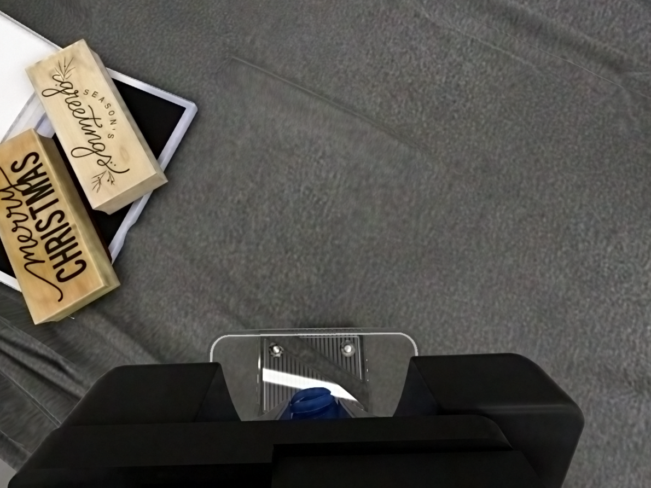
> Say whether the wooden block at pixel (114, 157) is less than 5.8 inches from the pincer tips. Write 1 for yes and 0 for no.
0
